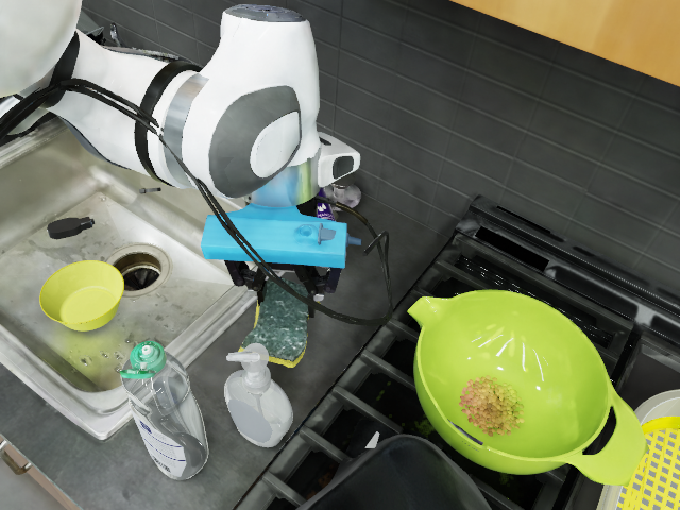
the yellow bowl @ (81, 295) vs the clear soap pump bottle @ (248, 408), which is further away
the yellow bowl

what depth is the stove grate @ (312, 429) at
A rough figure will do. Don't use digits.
sixty-three centimetres

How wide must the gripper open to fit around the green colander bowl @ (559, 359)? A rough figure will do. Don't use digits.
twenty centimetres

